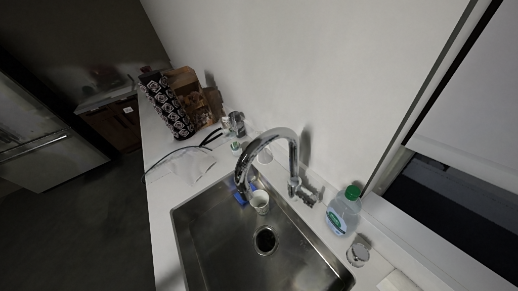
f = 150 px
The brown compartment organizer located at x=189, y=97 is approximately 0.158m in width.
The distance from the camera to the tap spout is 0.349m.
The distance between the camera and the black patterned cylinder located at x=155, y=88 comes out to 0.779m.
